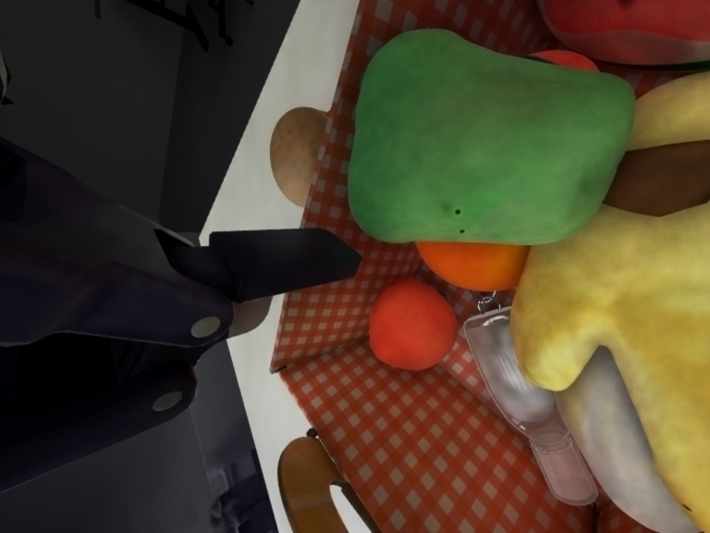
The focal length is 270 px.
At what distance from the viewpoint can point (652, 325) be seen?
69 mm

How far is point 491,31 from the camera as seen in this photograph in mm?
108

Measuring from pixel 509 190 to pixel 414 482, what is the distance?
0.134 metres

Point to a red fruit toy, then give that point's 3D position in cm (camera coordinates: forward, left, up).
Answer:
(404, 324), at (13.8, -2.6, -3.0)

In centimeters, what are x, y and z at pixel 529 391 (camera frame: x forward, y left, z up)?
(12.6, -8.2, -5.9)

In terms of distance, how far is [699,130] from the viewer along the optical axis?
6.7cm

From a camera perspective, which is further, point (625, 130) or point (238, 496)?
point (238, 496)

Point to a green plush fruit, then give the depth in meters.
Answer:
[505,177], 0.066 meters

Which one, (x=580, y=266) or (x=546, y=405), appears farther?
(x=546, y=405)

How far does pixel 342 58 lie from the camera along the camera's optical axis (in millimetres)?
230

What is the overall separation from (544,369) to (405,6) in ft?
0.429

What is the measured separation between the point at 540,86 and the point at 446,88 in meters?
0.021

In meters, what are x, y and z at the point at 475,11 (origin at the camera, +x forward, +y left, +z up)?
(0.100, -0.045, 0.096)

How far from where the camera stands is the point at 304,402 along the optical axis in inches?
6.00

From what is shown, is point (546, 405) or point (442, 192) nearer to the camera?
point (442, 192)

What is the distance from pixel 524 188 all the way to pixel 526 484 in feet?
0.489

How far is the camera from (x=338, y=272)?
0.073 metres

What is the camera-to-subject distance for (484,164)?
0.067 metres

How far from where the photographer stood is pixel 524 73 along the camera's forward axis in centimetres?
6.5
